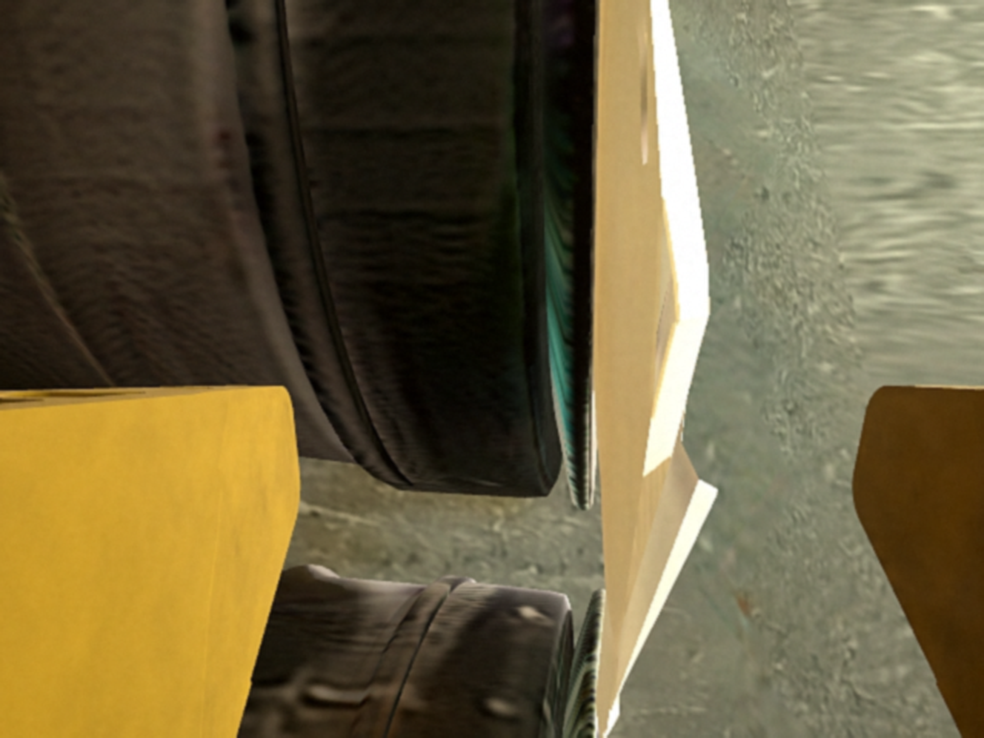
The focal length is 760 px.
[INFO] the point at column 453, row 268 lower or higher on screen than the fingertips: higher
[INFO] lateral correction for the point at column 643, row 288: right 14mm
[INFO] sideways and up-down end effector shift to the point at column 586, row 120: right 10mm and up 28mm
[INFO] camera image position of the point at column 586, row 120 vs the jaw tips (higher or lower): higher
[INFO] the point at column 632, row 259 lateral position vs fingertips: right 12mm
